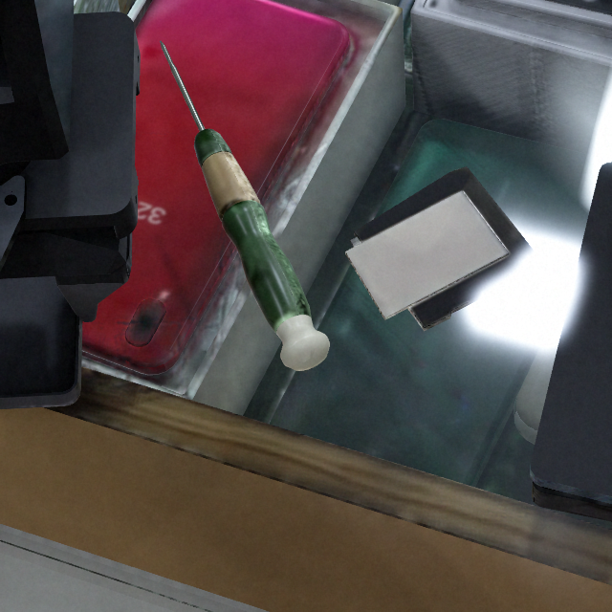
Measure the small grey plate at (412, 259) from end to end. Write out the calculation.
Physical span ≈ 5.1 cm
Opposite edges: (370, 296), (504, 213)
Apparent span = √((504 - 370)² + (296 - 213)²) = 158 px
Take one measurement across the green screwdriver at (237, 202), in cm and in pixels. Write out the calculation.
Physical span ≈ 1.3 cm
Opposite edges: (217, 213), (256, 194)
Apparent span = √((256 - 217)² + (213 - 194)²) = 43 px
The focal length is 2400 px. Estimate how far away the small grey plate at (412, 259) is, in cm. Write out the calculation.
Distance from the camera = focal length × physical span / apparent span = 2400 × 5.1 / 158 = 77.5 cm
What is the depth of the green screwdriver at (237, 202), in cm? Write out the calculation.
Distance from the camera = focal length × physical span / apparent span = 2400 × 1.3 / 43 = 72.6 cm
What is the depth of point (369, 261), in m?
0.744
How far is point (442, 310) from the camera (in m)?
0.735
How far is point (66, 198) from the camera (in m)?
0.626
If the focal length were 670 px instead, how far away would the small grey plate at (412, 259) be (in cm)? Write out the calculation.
Distance from the camera = focal length × physical span / apparent span = 670 × 5.1 / 158 = 21.6 cm
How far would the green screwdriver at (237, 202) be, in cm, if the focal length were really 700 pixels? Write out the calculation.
Distance from the camera = focal length × physical span / apparent span = 700 × 1.3 / 43 = 21.2 cm
